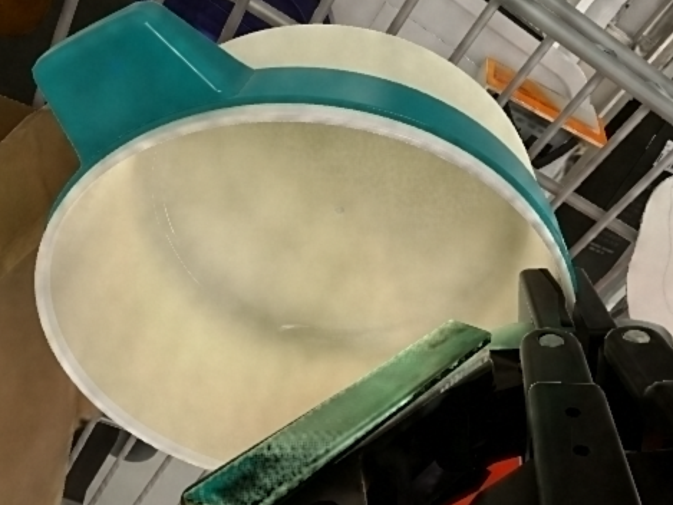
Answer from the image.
Seen from the camera, the surface at (19, 466) lies at a depth of 11.2 inches.
A straight line from the surface at (81, 465) to the surface at (270, 73) would be 25.3 inches long.
The surface at (22, 474) sits 11.5 inches from the camera.
The surface at (504, 380) has a depth from the camera of 4.7 inches.
